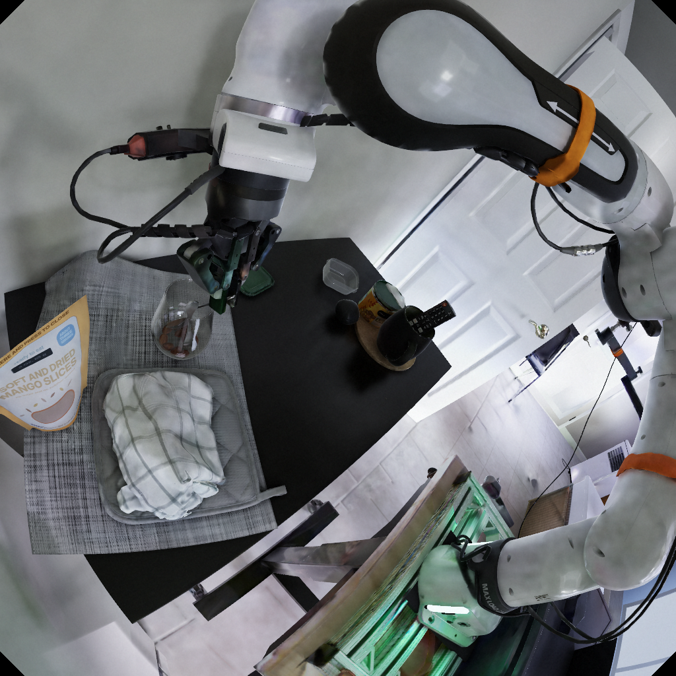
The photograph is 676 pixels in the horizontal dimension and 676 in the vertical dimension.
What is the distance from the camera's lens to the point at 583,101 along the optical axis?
11.3 cm

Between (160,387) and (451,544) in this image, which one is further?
(451,544)

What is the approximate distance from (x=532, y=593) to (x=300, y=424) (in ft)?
1.42

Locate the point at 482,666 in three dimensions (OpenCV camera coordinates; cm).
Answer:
(25.0, 57.0, 29.4)

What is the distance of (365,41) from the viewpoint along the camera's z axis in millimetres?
100

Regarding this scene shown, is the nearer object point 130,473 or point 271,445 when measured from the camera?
point 130,473

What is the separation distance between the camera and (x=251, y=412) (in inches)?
18.14

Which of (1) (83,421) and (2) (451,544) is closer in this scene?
(1) (83,421)

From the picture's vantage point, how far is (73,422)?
0.967 ft

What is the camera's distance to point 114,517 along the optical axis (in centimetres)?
26.1

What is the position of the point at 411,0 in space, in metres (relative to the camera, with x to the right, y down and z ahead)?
(0.034, -0.157, 0.084)

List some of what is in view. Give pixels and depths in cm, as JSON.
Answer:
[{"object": "black remote control", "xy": [436, 317], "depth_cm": 65.0}, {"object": "plastic container", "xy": [339, 276], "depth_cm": 79.3}, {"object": "black container", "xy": [403, 344], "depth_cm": 63.4}, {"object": "white checkered towel", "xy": [177, 408], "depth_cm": 32.6}]

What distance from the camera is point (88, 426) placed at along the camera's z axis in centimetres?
30.6

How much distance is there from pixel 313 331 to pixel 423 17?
57.0 cm

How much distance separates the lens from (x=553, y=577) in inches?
9.74

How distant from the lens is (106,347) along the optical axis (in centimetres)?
37.4

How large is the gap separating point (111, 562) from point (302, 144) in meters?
0.46

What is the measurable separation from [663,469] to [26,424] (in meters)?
0.70
